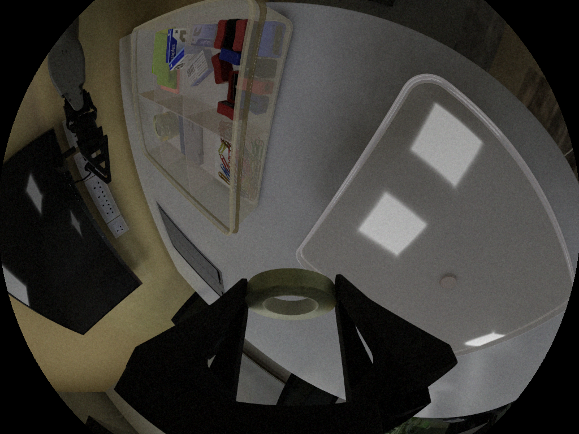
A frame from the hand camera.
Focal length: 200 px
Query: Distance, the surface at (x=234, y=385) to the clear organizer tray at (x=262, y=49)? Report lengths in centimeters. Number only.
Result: 20.6
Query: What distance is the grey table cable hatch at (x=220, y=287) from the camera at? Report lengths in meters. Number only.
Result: 0.668
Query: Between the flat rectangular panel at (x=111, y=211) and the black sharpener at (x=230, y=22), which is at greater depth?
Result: flat rectangular panel
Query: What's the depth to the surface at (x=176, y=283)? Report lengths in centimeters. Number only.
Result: 144.4
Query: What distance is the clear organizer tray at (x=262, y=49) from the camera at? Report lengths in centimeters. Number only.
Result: 10.7
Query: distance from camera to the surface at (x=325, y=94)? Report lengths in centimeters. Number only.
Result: 14.0
